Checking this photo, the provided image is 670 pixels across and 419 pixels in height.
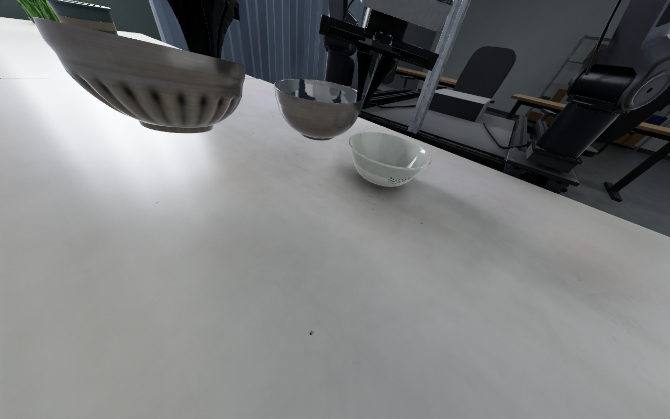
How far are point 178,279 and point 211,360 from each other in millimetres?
72

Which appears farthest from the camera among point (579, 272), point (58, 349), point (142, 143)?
point (142, 143)

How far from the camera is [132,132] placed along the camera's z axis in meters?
0.332

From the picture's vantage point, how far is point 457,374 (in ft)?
0.461

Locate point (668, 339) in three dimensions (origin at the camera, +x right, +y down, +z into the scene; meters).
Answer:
(0.318, 0.124, 0.186)

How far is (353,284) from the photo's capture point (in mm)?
182

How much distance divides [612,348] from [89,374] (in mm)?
392

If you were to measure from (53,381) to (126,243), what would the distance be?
0.100 metres

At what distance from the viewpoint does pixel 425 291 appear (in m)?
0.187

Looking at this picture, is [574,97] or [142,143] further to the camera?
[574,97]

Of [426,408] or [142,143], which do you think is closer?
[426,408]

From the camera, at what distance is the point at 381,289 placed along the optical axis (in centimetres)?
18.2

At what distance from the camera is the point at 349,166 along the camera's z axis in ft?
1.166

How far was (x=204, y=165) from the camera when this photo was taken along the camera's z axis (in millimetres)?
290

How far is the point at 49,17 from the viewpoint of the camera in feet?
3.490

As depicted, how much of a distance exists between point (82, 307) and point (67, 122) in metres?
0.392

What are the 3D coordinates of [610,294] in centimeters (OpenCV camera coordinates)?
(30.7, 9.4, 21.8)
